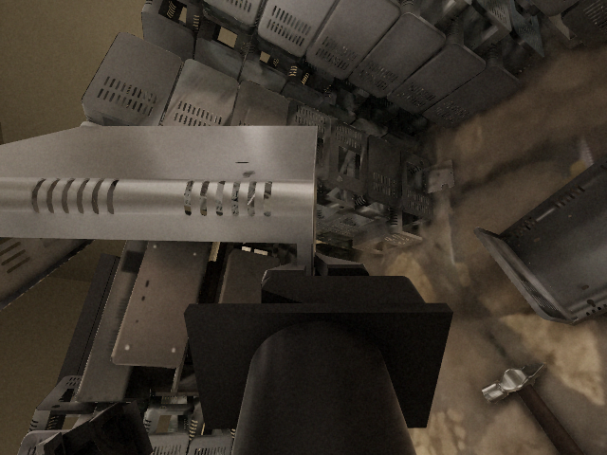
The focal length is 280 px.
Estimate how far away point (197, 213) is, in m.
0.141
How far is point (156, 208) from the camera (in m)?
0.142
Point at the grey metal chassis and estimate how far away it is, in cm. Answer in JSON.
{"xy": [41, 204], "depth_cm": 14.5}
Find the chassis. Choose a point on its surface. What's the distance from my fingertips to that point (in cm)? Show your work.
Where the fingertips would meet: pixel (311, 262), depth ~ 21.1 cm
Chassis: pixel (394, 51), depth ~ 56.6 cm
Ahead = object depth - fingertip depth = 56.6 - 21.1 = 35.5 cm
Right of the fingertips ~ 18.1 cm
Down from the fingertips ~ -38.9 cm
Distance = sqrt(ahead**2 + right**2 + down**2) = sqrt(35.5**2 + 18.1**2 + (-38.9)**2) = 55.7 cm
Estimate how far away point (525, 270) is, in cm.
50.2
